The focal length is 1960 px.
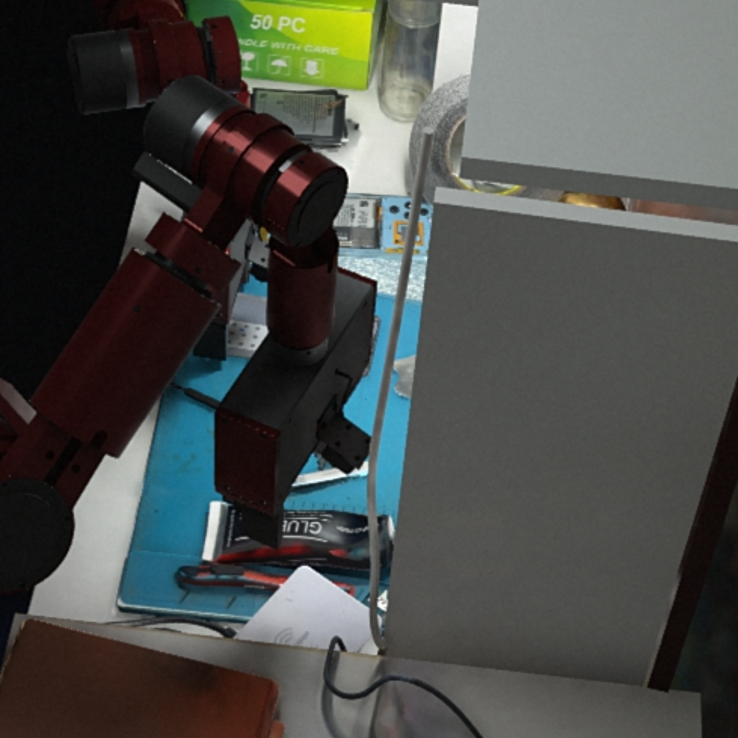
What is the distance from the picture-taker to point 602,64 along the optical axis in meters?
1.092

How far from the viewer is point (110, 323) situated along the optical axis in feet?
3.766

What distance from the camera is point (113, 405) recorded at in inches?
45.24

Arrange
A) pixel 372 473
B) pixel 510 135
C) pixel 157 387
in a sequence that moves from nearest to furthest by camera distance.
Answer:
pixel 510 135, pixel 157 387, pixel 372 473

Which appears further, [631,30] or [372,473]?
[372,473]

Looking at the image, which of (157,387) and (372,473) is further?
(372,473)

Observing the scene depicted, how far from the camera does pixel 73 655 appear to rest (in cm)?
132.7

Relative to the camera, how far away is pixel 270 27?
5.959 ft

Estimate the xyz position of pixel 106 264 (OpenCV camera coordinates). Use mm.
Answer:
(-366, -145, 2722)

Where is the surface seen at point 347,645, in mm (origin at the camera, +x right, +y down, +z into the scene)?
(-15, 198, 1410)

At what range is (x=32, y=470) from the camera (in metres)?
1.162

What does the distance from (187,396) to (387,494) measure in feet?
0.612

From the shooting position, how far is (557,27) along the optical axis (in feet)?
3.642

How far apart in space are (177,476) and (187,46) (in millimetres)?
353

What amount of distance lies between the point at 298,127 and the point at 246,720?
67.0cm

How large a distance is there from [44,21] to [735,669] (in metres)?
1.926

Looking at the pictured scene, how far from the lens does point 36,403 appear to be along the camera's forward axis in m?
1.158
